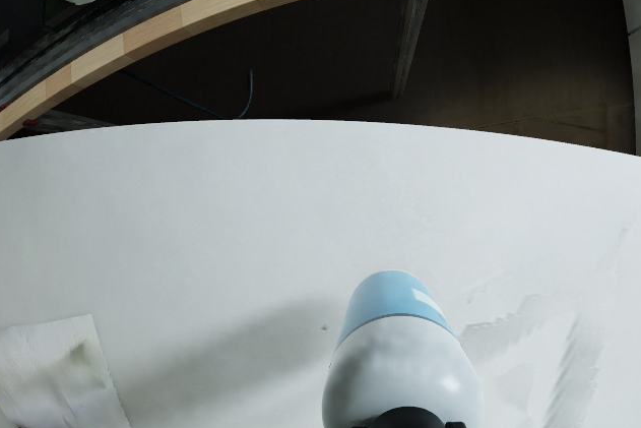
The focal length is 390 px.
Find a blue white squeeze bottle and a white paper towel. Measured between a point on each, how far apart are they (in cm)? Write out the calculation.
Blue white squeeze bottle: pixel (393, 366), depth ≈ 12.3 cm
White paper towel: pixel (75, 404), depth ≈ 35.5 cm
Difference across the image ≈ 42.2 cm
Depth difference = 35.5 - 12.3 = 23.2 cm
Distance = √(difference across the image² + depth difference²) = √(42.2² + 23.2²) = 48.2 cm
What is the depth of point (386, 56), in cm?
100.8
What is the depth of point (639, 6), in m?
0.846
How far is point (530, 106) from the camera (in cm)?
102.7
